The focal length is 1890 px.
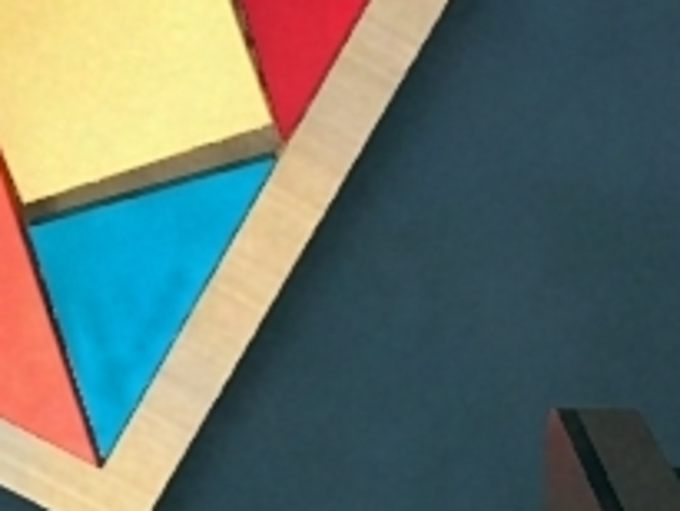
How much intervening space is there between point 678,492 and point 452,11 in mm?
125

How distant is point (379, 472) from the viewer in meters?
0.27

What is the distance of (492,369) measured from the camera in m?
0.27

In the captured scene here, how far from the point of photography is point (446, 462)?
0.27m

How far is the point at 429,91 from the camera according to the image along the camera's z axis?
0.840 ft

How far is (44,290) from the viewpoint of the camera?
0.841 feet

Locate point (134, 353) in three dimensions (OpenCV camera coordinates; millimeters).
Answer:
(-28, 13, 256)

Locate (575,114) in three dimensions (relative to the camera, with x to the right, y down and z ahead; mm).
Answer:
(32, -19, 258)

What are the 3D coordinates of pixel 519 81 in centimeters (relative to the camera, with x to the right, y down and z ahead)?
(2.4, -2.4, 25.6)

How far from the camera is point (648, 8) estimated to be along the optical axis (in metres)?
0.25

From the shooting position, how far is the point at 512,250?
26.3 cm

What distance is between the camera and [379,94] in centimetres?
24.8

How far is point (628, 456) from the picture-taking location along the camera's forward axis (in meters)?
0.14
